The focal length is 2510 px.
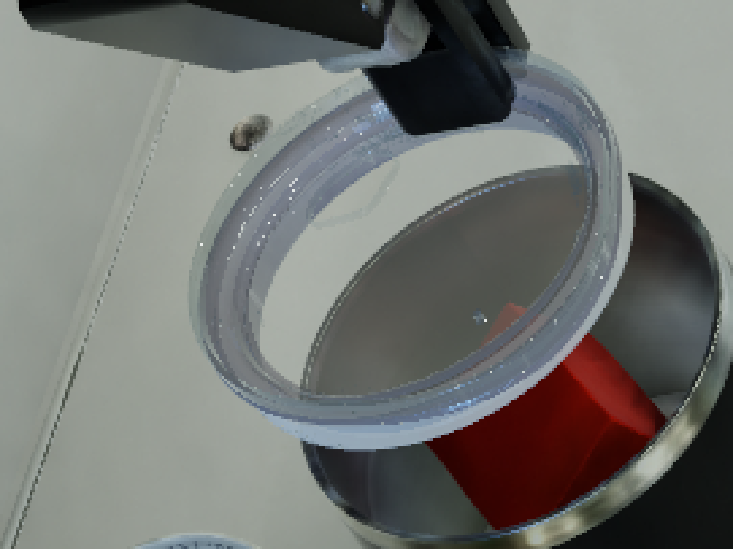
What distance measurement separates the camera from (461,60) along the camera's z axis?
0.424 metres

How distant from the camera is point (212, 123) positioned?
694 millimetres

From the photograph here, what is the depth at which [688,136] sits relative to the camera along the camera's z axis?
0.607 metres

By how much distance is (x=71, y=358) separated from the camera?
65.8cm

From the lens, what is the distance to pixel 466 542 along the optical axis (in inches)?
15.98

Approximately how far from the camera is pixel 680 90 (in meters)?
0.618

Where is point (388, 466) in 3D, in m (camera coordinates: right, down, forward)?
(0.004, 0.036, 0.468)

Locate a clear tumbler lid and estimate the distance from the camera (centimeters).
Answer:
(539, 263), 40.9 centimeters

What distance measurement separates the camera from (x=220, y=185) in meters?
0.676

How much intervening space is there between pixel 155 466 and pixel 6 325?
58mm

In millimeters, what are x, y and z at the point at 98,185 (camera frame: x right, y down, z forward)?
(-72, -24, 686)

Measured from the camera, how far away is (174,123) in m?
0.701
